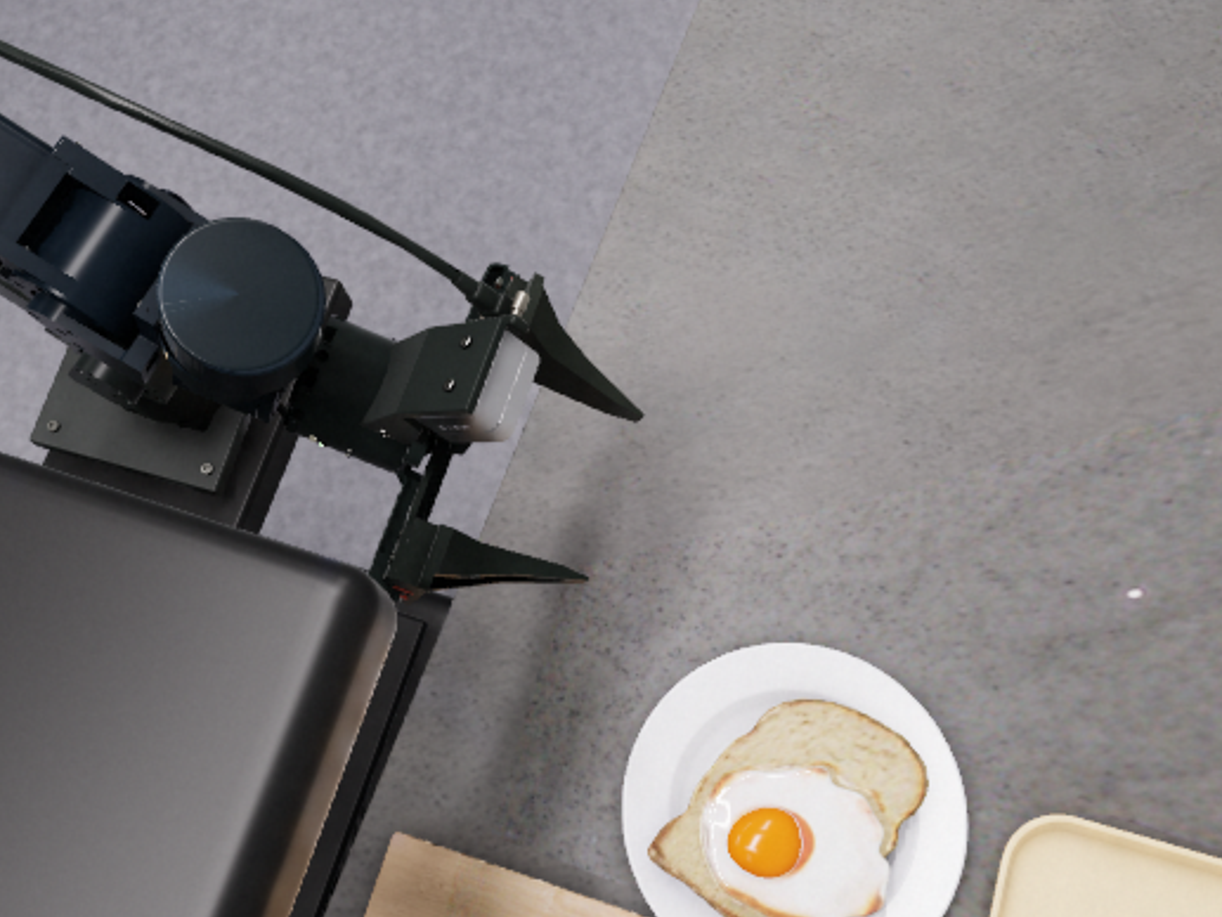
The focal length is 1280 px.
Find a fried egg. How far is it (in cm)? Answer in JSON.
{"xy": [759, 837], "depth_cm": 73.2}
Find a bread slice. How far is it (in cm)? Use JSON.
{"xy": [861, 740], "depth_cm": 76.4}
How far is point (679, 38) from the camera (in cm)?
187.5
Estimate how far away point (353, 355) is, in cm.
56.2
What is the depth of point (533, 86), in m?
1.877
